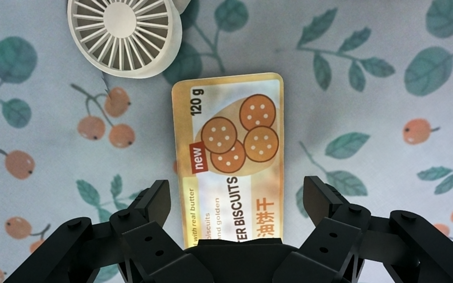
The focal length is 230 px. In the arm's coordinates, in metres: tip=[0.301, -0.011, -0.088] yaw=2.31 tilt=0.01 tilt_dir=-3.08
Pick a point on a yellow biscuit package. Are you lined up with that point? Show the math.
Yellow biscuit package: at (240, 180)
Where the gripper would land: (235, 181)
Offset right in the image ≈ 0.004 m
Offset up in the image ≈ 0.002 m
Image right, in the arm's axes = (cos(yaw), sin(yaw)) = (cos(2.31), sin(2.31)) = (-0.674, 0.739)
Image up, in the arm's axes = (-sin(yaw), cos(yaw)) = (-0.739, -0.674)
Move = offset right × image right + offset up × image up = 0.004 × (-0.674, 0.739) + 0.002 × (-0.739, -0.674) = (-0.004, 0.002) m
Target = tip + move = (0.301, -0.011) + (-0.004, 0.002) = (0.297, -0.009) m
Length of the move = √((-0.004)² + 0.002²) = 0.004 m
Lined up (within 0.02 m)? 0.004 < 0.02, so yes
